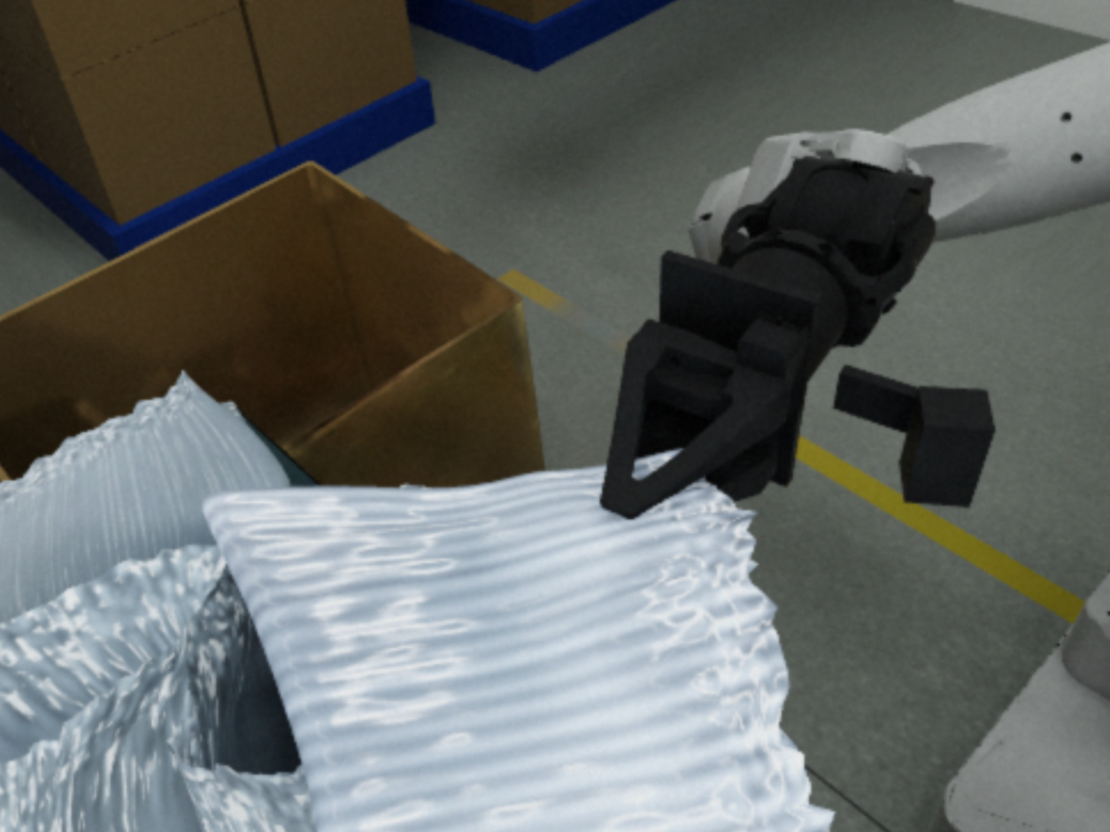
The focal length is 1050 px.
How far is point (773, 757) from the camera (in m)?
0.31
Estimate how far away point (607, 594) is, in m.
0.36
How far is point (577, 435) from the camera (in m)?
2.06
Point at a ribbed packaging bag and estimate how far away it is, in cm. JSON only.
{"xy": [577, 794], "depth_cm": 31.4}
